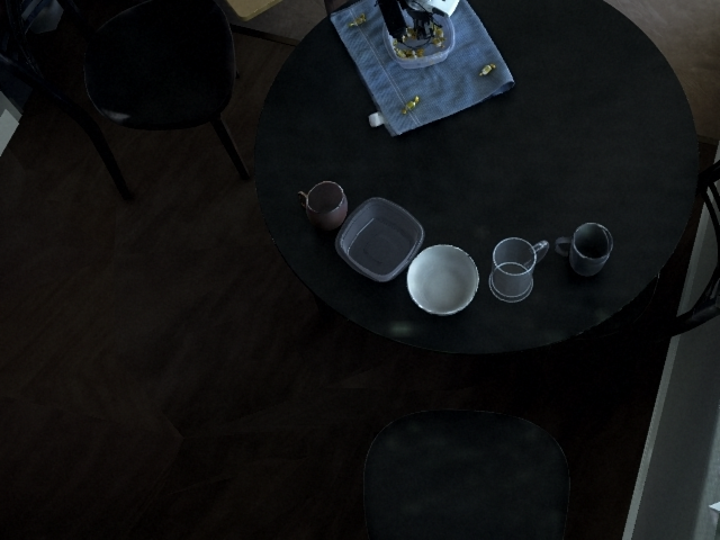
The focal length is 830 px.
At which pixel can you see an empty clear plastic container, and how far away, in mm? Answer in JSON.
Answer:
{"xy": [379, 228], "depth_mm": 1950}

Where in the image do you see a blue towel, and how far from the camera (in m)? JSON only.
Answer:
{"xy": [392, 83], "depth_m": 2.091}

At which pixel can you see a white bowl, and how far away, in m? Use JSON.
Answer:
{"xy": [435, 285], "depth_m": 1.875}

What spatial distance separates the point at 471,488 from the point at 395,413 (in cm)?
57.6

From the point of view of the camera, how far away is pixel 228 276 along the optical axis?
276.1 cm

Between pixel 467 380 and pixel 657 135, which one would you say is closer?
pixel 657 135

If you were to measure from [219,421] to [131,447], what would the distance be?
286 mm

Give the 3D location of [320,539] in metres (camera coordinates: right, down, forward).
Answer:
(-0.116, 0.780, 2.410)

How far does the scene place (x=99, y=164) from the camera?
2983 mm

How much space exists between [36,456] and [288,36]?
1.712 meters

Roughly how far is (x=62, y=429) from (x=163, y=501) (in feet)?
1.360

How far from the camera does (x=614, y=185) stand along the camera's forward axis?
6.345ft

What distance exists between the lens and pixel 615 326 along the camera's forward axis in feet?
6.898

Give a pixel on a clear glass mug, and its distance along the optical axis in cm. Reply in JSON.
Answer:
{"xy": [506, 254], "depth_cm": 181.8}

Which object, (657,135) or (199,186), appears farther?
(199,186)

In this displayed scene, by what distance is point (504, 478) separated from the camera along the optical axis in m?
1.984

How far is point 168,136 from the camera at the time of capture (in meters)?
2.998

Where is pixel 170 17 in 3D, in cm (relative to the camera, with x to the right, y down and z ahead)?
(-59.4, -79.1, 260.7)

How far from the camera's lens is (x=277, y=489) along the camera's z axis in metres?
2.477

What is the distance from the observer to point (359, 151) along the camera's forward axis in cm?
203.5

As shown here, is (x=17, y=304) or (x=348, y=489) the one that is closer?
(x=348, y=489)

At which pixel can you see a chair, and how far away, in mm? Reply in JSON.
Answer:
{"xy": [173, 74], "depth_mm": 2528}
